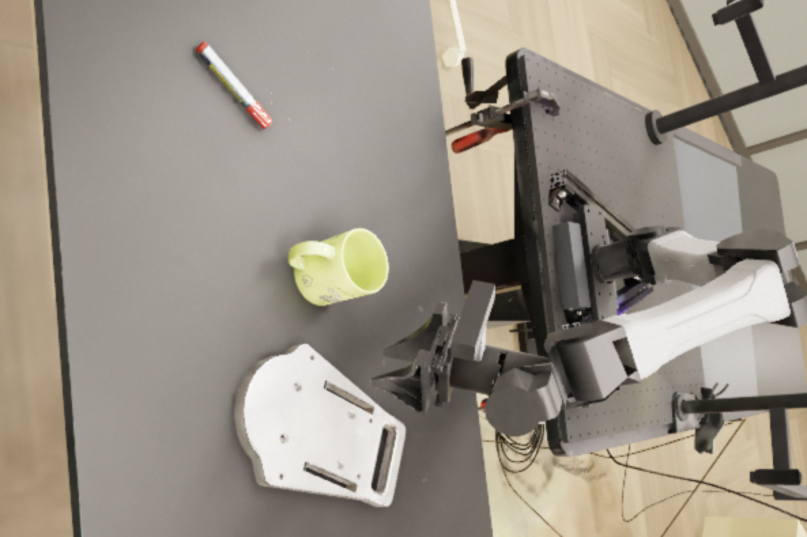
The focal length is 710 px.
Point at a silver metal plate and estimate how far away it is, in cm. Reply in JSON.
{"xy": [285, 385], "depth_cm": 89.4}
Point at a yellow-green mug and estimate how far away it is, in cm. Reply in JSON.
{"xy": [331, 264], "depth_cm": 90.0}
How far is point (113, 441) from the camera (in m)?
0.752
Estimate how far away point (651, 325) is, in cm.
75.0
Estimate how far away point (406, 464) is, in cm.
106.0
